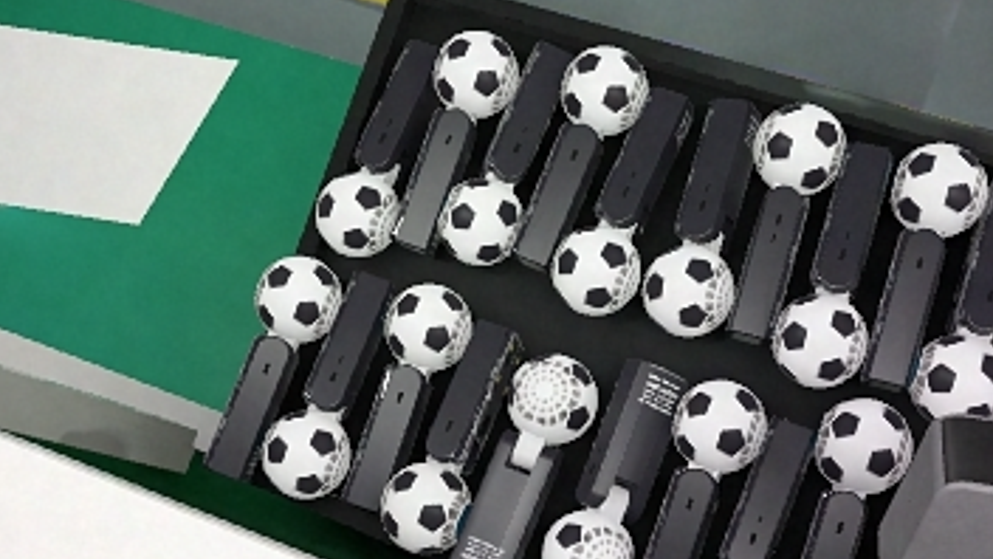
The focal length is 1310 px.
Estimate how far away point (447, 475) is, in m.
0.93
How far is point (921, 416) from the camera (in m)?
0.92
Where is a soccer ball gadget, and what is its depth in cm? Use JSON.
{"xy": [678, 306], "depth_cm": 91.8}
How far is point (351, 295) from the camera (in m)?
0.99
